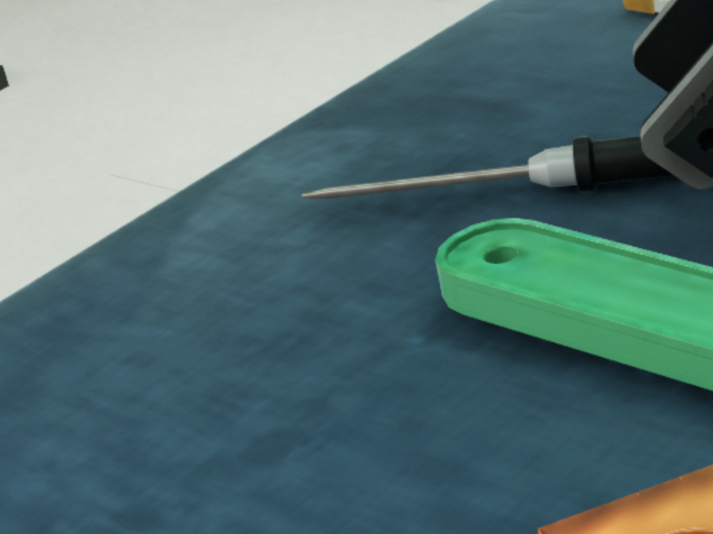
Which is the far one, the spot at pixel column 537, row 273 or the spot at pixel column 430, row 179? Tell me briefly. The spot at pixel column 430, row 179 is the more distant one.
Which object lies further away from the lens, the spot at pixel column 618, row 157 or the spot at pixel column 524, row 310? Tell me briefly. The spot at pixel column 618, row 157 is the farther one.
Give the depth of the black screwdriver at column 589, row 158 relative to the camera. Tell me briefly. 444 millimetres or so.
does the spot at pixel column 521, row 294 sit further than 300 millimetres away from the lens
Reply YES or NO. YES
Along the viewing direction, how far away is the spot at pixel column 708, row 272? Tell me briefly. Estimated at 377 millimetres.
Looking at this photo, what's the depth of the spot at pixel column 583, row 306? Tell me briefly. Roughly 374 millimetres from the viewpoint.
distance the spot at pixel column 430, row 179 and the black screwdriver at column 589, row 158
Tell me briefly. I get 42 millimetres.
